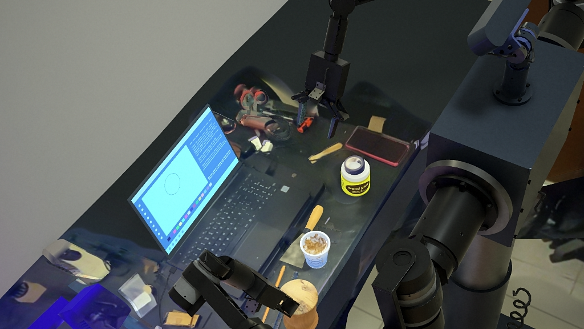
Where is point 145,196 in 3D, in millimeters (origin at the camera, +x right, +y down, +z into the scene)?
(-355, 77, 1842)

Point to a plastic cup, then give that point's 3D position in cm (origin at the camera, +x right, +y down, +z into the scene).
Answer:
(316,240), at (6.2, 18.8, 188.8)

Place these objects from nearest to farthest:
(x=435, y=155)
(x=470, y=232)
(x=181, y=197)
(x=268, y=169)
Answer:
1. (x=470, y=232)
2. (x=435, y=155)
3. (x=181, y=197)
4. (x=268, y=169)

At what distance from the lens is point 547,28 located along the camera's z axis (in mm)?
1512

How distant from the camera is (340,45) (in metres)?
1.83

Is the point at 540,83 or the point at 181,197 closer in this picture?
the point at 540,83

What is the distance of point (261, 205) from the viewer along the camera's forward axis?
201.8cm

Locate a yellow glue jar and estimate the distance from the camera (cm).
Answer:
[358, 186], 201.0 cm

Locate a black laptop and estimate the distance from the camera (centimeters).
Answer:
(219, 221), 200.1 centimeters

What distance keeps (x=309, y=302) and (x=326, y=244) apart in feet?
0.65

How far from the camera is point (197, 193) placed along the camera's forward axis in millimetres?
1985

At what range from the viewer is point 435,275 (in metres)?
1.17

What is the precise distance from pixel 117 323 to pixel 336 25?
0.85 metres

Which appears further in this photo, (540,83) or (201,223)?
(201,223)

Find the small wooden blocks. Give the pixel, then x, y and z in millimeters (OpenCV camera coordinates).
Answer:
[179, 321], at (-271, 379, 1835)

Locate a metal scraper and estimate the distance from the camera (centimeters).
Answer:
(296,251), 194.1 centimeters

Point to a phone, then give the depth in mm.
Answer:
(380, 145), 2141 mm

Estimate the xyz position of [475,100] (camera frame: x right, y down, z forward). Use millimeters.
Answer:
(322, -112, 1333)

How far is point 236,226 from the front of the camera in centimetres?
198.4

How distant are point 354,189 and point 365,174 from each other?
0.06 meters

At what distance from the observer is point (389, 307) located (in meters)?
1.15

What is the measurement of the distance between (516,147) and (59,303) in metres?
1.06

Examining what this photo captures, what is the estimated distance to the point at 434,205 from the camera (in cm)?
126.4
